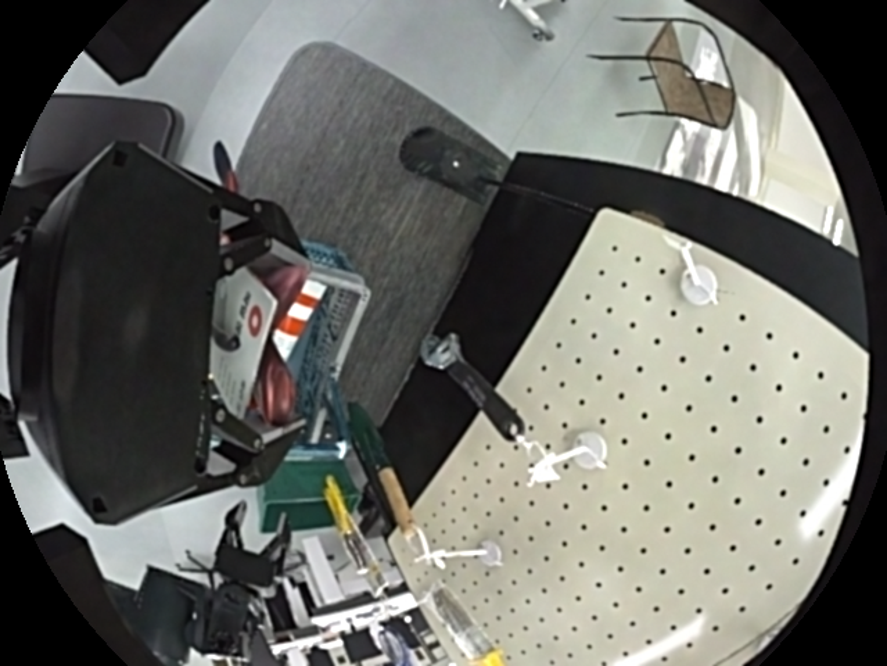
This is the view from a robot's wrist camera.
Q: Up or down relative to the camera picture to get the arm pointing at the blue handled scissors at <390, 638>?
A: Nudge it down.
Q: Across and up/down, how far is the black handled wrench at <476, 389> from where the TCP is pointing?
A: Approximately 9.9cm to the right and 3.4cm down.
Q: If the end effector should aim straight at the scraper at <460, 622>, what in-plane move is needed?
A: Adjust 9.2cm to the right and 24.5cm down.
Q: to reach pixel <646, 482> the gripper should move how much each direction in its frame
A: Go 24.8cm to the right, 11.5cm down and 8.2cm forward.
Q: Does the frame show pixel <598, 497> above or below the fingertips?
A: In the frame, pixel <598, 497> is below the fingertips.
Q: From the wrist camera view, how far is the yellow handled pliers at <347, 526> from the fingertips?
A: Estimated at 38.6cm.
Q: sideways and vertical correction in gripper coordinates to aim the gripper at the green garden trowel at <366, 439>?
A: To line the gripper up with the green garden trowel at <366, 439> in its own frame, it should move 4.5cm to the left and 11.8cm down.
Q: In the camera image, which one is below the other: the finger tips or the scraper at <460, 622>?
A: The scraper at <460, 622> appears below the finger tips in the camera image.
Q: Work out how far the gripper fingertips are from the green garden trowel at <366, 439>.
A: 28.0cm from the fingertips.
